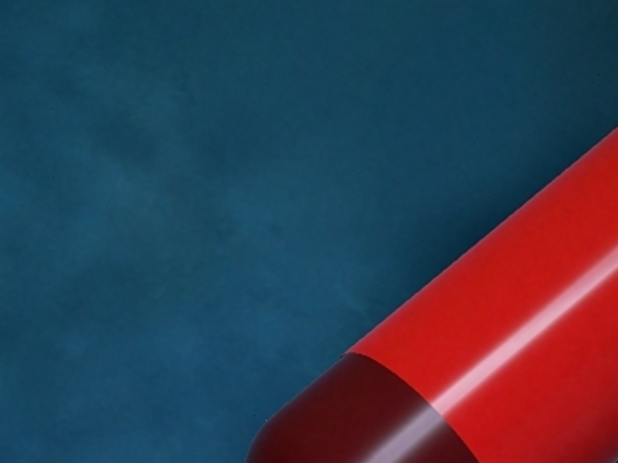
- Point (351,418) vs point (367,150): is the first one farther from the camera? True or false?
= false
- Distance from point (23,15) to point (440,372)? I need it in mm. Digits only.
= 155
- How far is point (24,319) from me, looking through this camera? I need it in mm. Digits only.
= 604
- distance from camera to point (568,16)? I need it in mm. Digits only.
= 636
